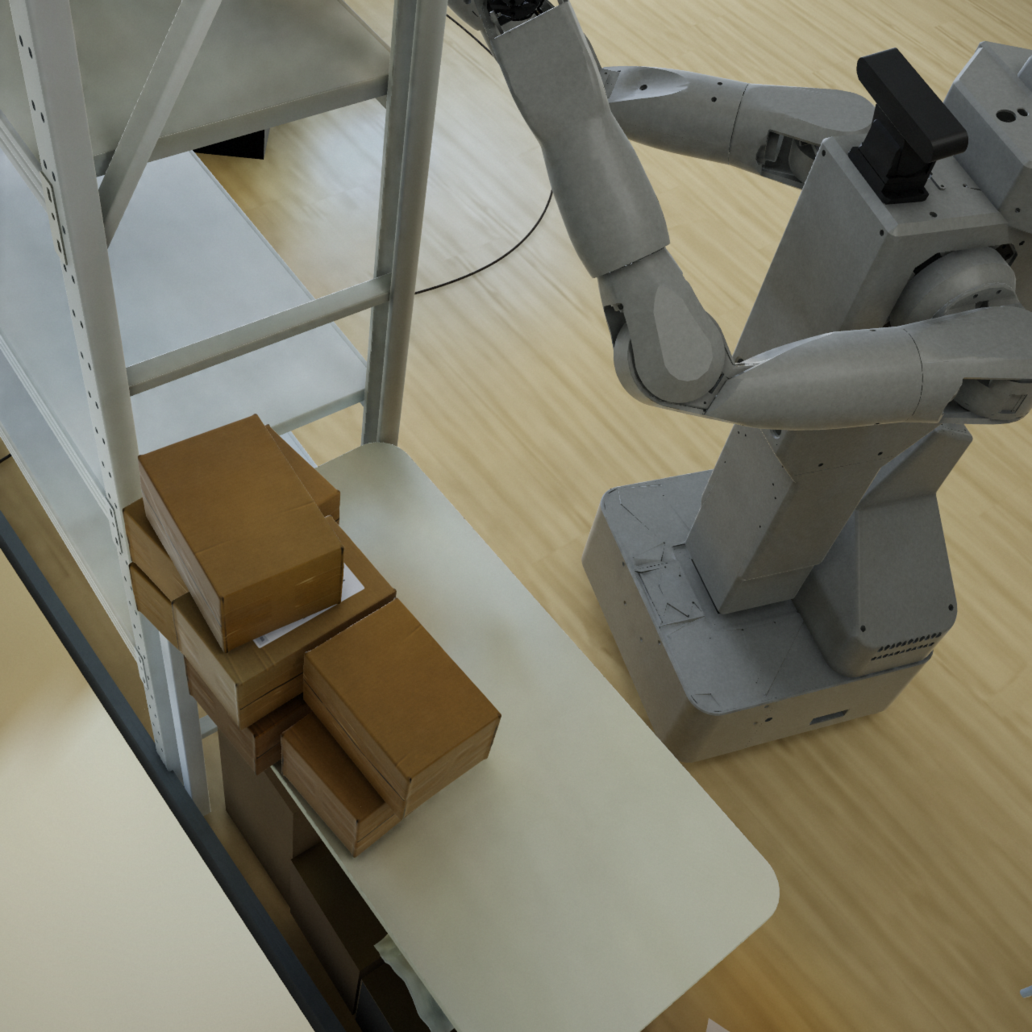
- Could you tell me the width of the brown parcel at column 382, row 684 (cm)?
= 19.3
- How wide is the brown cardboard parcel at column 241, row 523 from the gripper's point of view (cm)?
= 15.8
- How much is the distance from the brown cardboard parcel at column 241, row 523 to the brown parcel at column 382, row 684 (cm)?
= 21.2
- Say the depth of the brown parcel at column 382, row 684. I need it in cm.
= 120.0
- What distance is the brown cardboard parcel at column 241, row 523 from the camera at (cm)?
= 116.8
